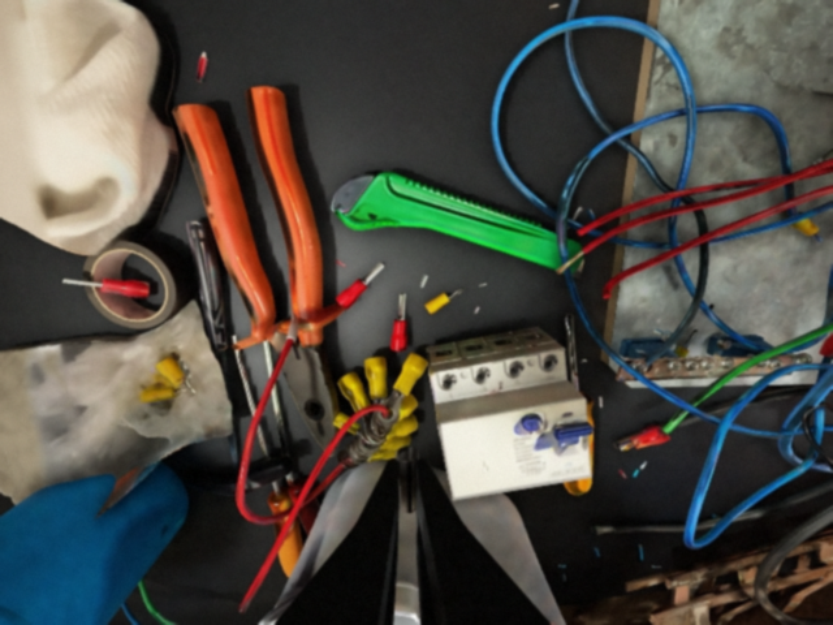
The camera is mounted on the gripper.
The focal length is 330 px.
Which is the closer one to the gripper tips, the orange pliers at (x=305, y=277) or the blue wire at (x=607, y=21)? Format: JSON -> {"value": "orange pliers"}
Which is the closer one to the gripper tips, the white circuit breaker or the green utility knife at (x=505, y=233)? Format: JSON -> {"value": "white circuit breaker"}
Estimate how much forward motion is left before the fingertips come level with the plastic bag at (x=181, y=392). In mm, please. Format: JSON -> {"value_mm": 106}
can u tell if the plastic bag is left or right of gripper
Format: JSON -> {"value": "left"}
